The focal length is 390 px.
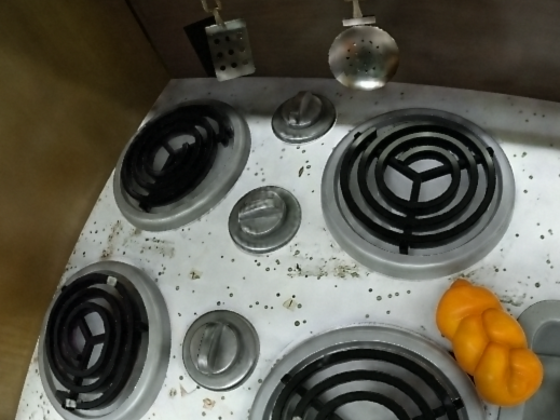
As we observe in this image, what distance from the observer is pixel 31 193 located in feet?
0.901

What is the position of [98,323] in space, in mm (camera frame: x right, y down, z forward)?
(-141, 85, 267)

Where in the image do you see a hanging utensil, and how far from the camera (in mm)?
(342, 44), 220 mm

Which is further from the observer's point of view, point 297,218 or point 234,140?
point 234,140

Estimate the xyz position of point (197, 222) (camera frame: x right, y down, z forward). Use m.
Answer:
(-0.063, 0.010, 0.291)

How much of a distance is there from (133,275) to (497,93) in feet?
1.051

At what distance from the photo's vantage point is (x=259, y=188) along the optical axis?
284 millimetres

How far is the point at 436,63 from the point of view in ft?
0.888

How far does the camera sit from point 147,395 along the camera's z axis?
226 millimetres

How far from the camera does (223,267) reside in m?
0.265

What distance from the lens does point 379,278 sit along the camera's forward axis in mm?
228

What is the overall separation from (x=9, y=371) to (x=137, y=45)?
0.321m

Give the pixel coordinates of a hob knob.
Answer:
(255, 218)

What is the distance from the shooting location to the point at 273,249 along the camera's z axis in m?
0.259

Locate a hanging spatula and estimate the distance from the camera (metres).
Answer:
(229, 72), 0.264 metres

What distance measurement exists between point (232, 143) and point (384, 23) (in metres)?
0.154

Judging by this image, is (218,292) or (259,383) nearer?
(259,383)

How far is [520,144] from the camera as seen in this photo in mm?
241

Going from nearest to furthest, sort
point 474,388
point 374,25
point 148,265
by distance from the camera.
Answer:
1. point 474,388
2. point 374,25
3. point 148,265

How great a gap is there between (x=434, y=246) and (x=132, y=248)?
0.229m

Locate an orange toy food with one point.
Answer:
(479, 337)
